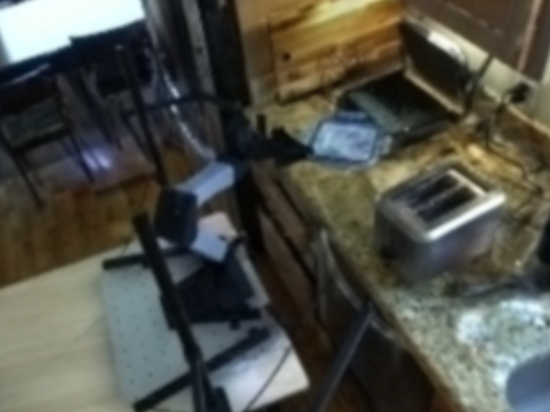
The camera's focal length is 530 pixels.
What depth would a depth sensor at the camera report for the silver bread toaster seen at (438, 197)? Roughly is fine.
Depth: 1.4 meters.
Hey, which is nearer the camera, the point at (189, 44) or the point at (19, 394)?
I'd say the point at (19, 394).
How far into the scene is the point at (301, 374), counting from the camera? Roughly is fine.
Its depth is about 1.4 meters.
